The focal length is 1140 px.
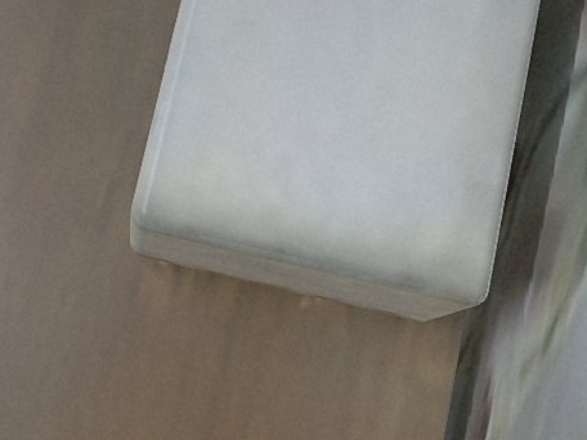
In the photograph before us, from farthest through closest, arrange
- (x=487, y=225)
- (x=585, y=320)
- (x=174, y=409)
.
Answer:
(x=174, y=409) > (x=487, y=225) > (x=585, y=320)

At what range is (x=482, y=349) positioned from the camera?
11.15 inches

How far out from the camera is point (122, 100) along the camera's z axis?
0.861ft

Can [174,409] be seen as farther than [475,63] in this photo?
Yes

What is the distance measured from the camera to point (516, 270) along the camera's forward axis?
27.1 cm

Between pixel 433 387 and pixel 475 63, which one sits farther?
pixel 433 387

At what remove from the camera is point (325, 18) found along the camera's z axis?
0.727 feet

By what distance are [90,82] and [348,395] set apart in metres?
0.093

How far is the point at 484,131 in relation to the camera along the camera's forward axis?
0.223m

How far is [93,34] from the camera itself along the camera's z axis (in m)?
0.265

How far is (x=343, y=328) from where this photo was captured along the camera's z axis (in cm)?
25.9

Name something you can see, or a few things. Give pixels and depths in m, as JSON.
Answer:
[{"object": "white box", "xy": [317, 111], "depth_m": 0.218}]

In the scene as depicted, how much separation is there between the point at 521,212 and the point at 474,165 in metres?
0.065

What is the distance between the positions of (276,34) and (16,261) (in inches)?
3.21

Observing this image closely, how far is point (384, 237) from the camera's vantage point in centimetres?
21.6

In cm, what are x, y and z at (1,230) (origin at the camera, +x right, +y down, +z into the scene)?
(-6.6, 0.2, 25.4)

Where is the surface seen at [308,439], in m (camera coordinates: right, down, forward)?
(0.003, 0.049, 0.254)

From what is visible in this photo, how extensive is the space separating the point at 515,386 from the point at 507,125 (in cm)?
5.5
